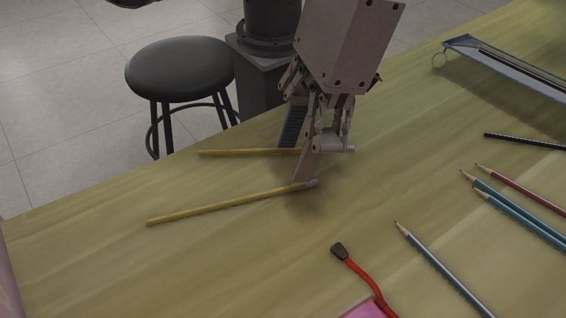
### I want to know how far the black pencil at (550,83) is from the camera. Reply in plain English.
57.7 centimeters or so.

### How do the yellow pencil at (245,198) and the blue pen pouch at (463,46) compare, which is closer to the camera? Reply in plain English.
Pretty sure it's the yellow pencil.

### Compared with the teal pencil at (485,186), is the spot at (117,139) closer to the camera? True or false?
false

### what is distance between the spot at (63,215) and the black pencil at (550,83)
Reply in plain English.
62.7 centimeters or so.

### Which is the more distant of the spot at (63,215) and the spot at (22,202)? Reply in plain English.
That's the spot at (22,202).

### What's the straight distance from the teal pencil at (485,186) over to the blue pen pouch at (463,46)? Reply in plain English.
It comes to 26.5 centimeters.

